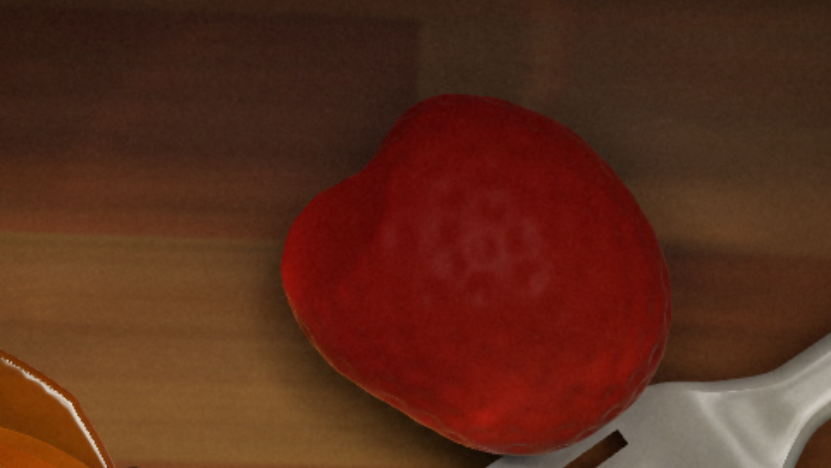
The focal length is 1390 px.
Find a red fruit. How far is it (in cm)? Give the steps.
Pixel: (487, 317)
Opposite edges: (370, 160), (615, 419)
Size in pixels = sqrt((615 - 370)**2 + (419 - 160)**2) = 357 px
Actual size ~ 4.0 cm
Depth = focal length * actual size / size in pixels = 1390 * 4.0 / 357 = 15.6 cm
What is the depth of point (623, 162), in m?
0.19
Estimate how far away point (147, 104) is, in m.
0.19
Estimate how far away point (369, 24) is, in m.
0.19
